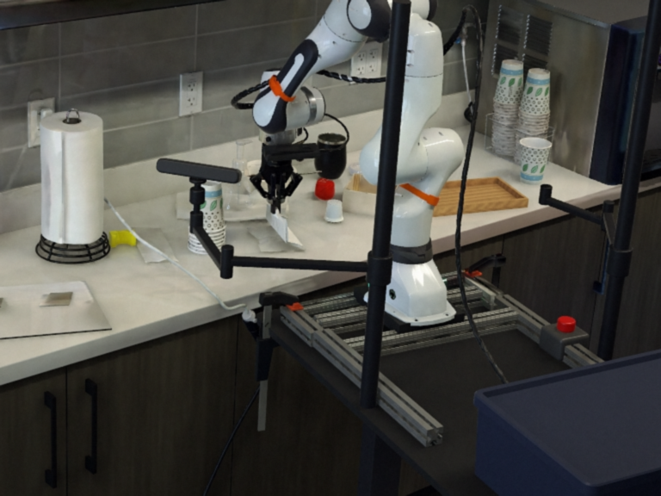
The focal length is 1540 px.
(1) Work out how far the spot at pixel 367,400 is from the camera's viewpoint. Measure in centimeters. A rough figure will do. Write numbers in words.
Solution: three hundred ten centimetres
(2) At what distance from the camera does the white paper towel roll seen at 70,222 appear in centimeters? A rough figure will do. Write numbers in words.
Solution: three hundred fifty-three centimetres
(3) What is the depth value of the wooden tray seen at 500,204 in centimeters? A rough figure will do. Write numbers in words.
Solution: four hundred five centimetres
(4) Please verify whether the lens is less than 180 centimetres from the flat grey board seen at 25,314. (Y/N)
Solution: N
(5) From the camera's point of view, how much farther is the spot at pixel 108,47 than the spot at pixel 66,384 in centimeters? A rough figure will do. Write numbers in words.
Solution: forty-nine centimetres
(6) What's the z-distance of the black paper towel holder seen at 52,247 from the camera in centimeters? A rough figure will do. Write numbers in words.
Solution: three hundred fifty-seven centimetres
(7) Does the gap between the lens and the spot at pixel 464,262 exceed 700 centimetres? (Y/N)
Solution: N
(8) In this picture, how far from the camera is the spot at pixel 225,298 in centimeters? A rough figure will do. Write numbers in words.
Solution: three hundred forty-six centimetres
